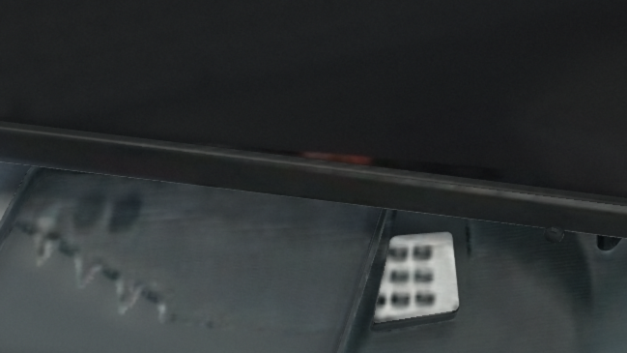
the depth at the small white remote control seen at [416, 297]? In metres, please. 0.538
Compare the depth of the spot at [206, 213] and the spot at [87, 70]. Which is farther? spot at [206, 213]
Determine whether the spot at [230, 269] is positioned at a distance of less than 0.8 m from the camera. Return a boolean. true
Depth reading at the spot at [430, 91]? In metres, please. 0.437
Depth-wise, how much farther is the spot at [465, 204] than the spot at [277, 22]? In metres, please. 0.070
I want to know how far the spot at [158, 77] is from the camera. In metres, please. 0.442
